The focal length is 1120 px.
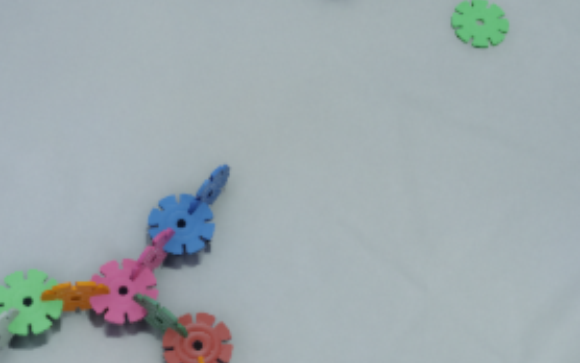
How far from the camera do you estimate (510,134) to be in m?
0.61

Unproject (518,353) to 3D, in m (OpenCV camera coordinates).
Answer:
(0.113, 0.085, 0.555)

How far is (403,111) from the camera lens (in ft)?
2.01

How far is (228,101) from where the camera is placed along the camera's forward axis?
60.5cm

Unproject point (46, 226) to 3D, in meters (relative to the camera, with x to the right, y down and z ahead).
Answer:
(-0.122, 0.023, 0.561)

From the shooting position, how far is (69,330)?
0.54 m

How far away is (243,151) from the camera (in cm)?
59.2

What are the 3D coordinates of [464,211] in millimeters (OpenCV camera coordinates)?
(91, 16, 588)

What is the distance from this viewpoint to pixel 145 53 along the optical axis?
61.4 cm

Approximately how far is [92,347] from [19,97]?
0.15m

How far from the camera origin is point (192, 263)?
56.0 cm

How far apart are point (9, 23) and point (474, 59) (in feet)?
0.85

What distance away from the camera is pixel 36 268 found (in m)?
0.55

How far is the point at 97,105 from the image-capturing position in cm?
59.6
